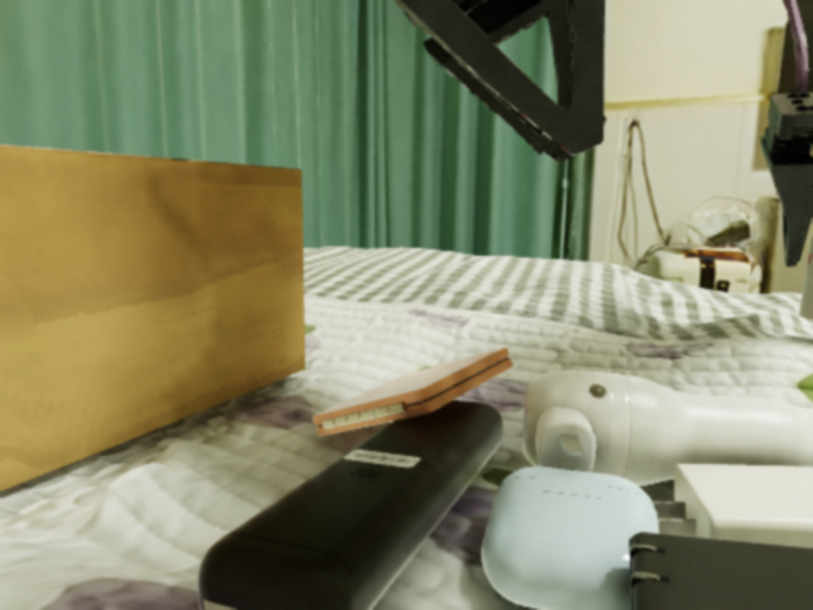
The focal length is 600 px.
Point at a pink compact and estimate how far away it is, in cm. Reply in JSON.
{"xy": [415, 391], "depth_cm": 23.4}
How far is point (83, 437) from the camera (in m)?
0.228
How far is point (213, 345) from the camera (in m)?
0.279
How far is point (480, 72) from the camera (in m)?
0.192
